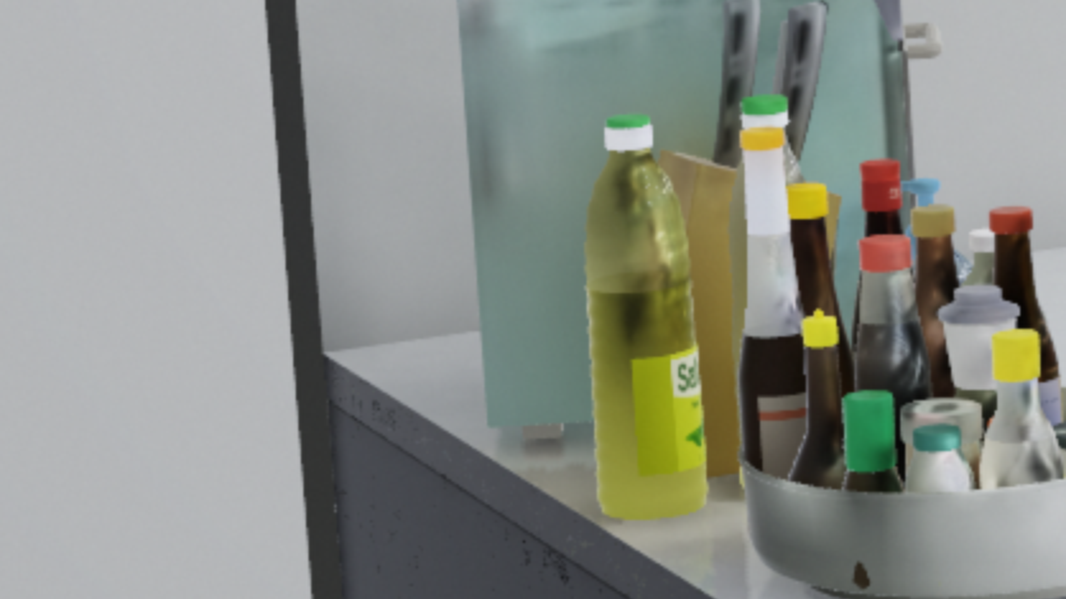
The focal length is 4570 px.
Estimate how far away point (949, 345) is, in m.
3.047
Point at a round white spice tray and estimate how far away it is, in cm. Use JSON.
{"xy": [924, 544], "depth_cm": 294.3}
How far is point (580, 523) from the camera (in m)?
3.289
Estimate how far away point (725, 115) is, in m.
3.375
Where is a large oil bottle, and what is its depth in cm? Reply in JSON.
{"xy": [638, 460], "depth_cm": 325.1}
